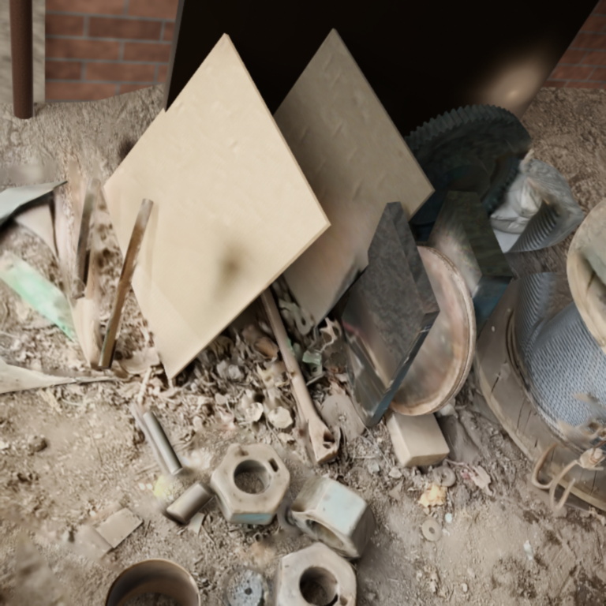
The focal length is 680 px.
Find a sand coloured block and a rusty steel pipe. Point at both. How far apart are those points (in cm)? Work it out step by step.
Sand coloured block: pixel (423, 447), depth: about 164.5 cm
Rusty steel pipe: pixel (167, 570), depth: about 121.0 cm
Gap in the image plane: about 54.8 cm
Depth gap = 164.5 - 121.0 = 43.5 cm
Straight-line distance = sqrt(gap in the image plane^2 + depth gap^2) = sqrt(54.8^2 + 43.5^2) = 70.0 cm
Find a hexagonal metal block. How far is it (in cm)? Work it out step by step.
Position in the image: (342, 590)
Edge pixels: (274, 574), (356, 574)
Apparent size = 356 - 274 = 82 px
Physical size: about 16.7 cm
Depth = focal length * physical size / apparent size = 680 * 16.7 / 82 = 138.5 cm
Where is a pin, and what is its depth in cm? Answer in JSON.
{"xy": [156, 426], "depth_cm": 154.2}
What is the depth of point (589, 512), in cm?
174.6
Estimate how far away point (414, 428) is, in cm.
167.1
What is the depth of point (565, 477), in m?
1.76
